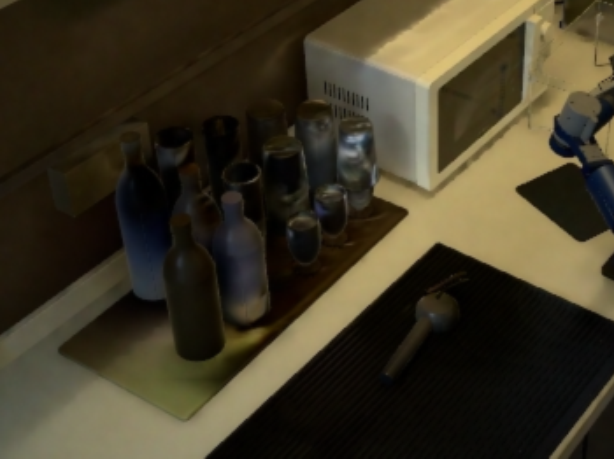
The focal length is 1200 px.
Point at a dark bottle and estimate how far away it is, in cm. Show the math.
Pixel: (192, 312)
Edge pixels: (165, 291), (217, 283)
Apparent span = √((217 - 165)² + (291 - 283)²) = 53 px
True span ≈ 7.7 cm
Distance from the camera = focal length · true span / apparent span = 1200 · 7.7 / 53 = 174.3 cm
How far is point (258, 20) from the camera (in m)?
2.154
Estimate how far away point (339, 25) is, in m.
2.279
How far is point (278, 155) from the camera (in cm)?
205.8
